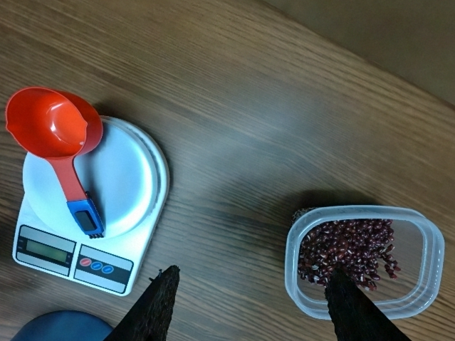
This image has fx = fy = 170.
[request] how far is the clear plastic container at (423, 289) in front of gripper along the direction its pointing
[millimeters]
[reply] 45
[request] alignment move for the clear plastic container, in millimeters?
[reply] right: 189 and down: 104
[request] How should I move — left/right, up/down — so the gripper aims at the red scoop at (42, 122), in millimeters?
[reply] left: 210 and up: 64
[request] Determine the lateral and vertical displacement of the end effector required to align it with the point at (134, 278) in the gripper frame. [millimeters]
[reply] left: 152 and down: 134
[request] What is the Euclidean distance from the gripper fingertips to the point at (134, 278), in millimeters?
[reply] 216
